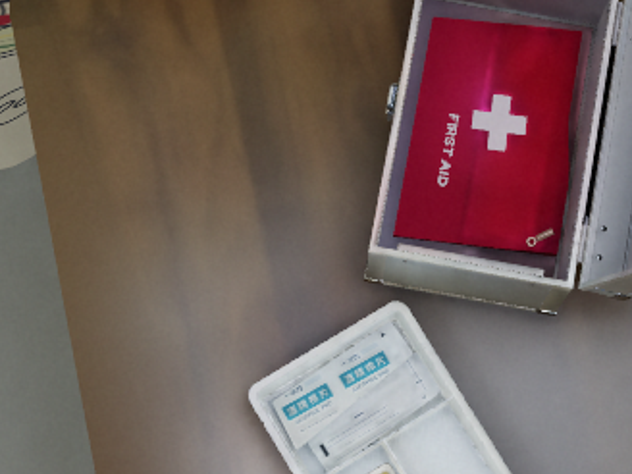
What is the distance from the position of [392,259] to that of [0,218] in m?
0.971

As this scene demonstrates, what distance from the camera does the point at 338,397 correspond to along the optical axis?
1.620m

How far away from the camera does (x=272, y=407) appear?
1.629 meters

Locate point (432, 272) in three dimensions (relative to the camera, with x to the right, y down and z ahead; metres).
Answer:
(0.091, 0.028, 1.574)

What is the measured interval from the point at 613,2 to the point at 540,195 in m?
0.174

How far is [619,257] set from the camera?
1.541m

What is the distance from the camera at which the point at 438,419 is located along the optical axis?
1.627 meters

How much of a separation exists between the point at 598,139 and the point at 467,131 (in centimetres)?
14.5

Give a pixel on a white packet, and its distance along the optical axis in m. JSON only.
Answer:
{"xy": [415, 376], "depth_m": 1.628}

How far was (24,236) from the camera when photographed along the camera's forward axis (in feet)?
7.932

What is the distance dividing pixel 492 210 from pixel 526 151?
59 mm

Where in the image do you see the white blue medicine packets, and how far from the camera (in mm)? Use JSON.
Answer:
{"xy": [347, 368], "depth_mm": 1625}

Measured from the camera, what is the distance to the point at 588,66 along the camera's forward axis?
1.684 m

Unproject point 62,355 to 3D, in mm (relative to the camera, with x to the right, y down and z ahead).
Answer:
(-296, 138, 2387)

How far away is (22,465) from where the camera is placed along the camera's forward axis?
2359mm

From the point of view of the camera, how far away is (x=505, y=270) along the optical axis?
1534 mm
